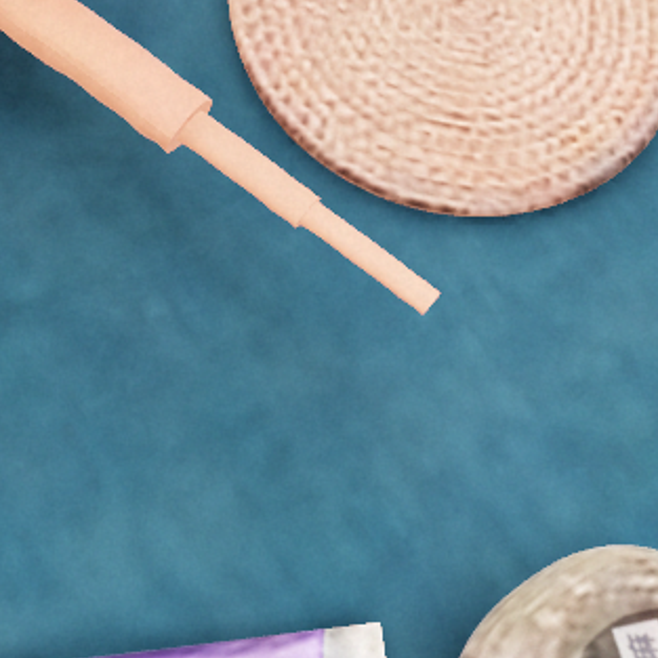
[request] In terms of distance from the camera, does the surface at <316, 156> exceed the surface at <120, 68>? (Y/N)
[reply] Y
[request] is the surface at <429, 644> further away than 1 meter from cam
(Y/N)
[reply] N
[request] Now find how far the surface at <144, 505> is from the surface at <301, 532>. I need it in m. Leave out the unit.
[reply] 0.049
